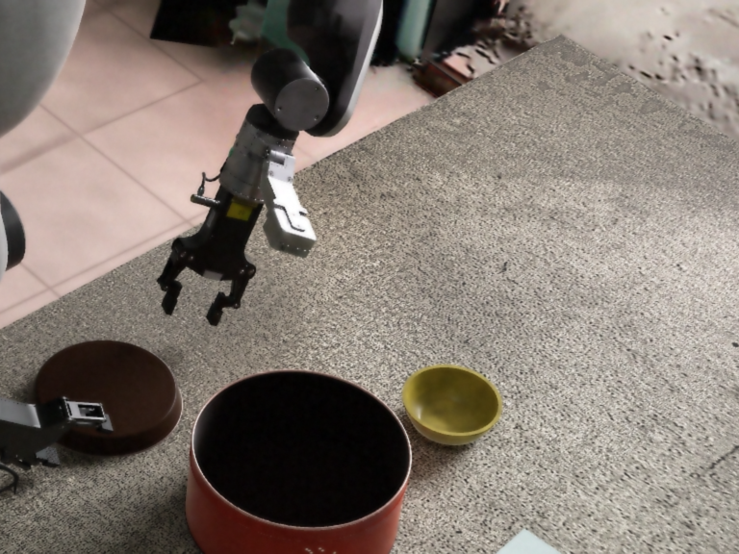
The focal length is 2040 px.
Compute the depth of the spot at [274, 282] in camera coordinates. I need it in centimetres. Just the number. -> 225
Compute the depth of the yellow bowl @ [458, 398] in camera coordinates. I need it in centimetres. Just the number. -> 214
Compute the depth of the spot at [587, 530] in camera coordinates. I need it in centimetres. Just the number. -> 203
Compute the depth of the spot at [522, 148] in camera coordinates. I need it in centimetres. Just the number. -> 250
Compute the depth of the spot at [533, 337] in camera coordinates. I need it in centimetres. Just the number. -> 223
